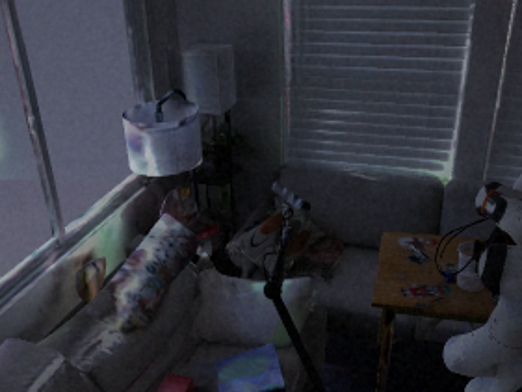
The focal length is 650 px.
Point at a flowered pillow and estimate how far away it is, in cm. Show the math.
Location: (171, 244)
Opposite edges: (126, 261), (163, 290)
Size in the image = √((163 - 126)² + (290 - 261)²) = 47 px
Physical size ≈ 21.0 cm
Distance = focal length × physical size / size in the image = 650 × 21.0 / 47 = 290.4 cm
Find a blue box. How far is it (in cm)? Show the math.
Location: (244, 381)
Opposite edges: (217, 386), (282, 375)
Size in the image = √((282 - 217)² + (386 - 375)²) = 66 px
Physical size ≈ 26.1 cm
Distance = focal length × physical size / size in the image = 650 × 26.1 / 66 = 257.0 cm
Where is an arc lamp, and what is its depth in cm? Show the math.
Location: (158, 145)
Opposite edges: (128, 155), (202, 150)
Size in the image = √((202 - 128)² + (155 - 150)²) = 74 px
Physical size ≈ 34.5 cm
Distance = focal length × physical size / size in the image = 650 × 34.5 / 74 = 303.0 cm
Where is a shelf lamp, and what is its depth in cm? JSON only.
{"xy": [203, 77], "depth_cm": 342.0}
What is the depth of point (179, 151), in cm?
296.6
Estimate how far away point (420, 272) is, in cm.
231.2
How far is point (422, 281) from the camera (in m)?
2.262
